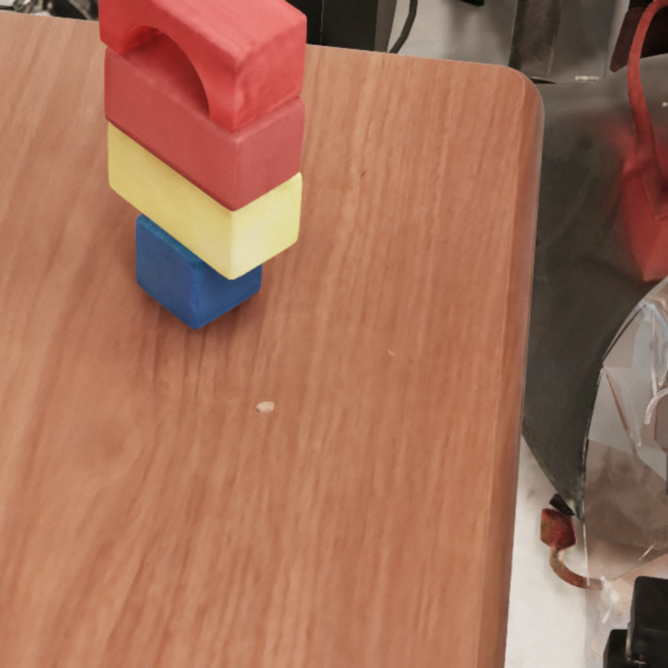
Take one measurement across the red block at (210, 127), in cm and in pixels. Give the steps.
Real size: about 6.7 cm
Edges: (104, 78), (299, 169)
Apparent size = sqrt((299 - 104)^2 + (169 - 78)^2) = 215 px
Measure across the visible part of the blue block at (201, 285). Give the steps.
Real size: about 3.8 cm
Edges: (135, 257), (242, 302)
Apparent size = sqrt((242 - 135)^2 + (302 - 257)^2) = 116 px
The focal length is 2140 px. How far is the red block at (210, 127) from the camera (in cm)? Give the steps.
Distance from the camera = focal length * real size / apparent size = 2140 * 6.7 / 215 = 66.7 cm
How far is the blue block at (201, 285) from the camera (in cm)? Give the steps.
Distance from the camera = focal length * real size / apparent size = 2140 * 3.8 / 116 = 70.1 cm
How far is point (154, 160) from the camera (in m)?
0.663
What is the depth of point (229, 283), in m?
0.688
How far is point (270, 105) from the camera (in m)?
0.626
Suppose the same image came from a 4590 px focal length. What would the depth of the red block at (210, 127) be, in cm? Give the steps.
Distance from the camera = focal length * real size / apparent size = 4590 * 6.7 / 215 = 143.0 cm
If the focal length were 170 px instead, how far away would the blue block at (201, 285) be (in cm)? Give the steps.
Distance from the camera = focal length * real size / apparent size = 170 * 3.8 / 116 = 5.6 cm
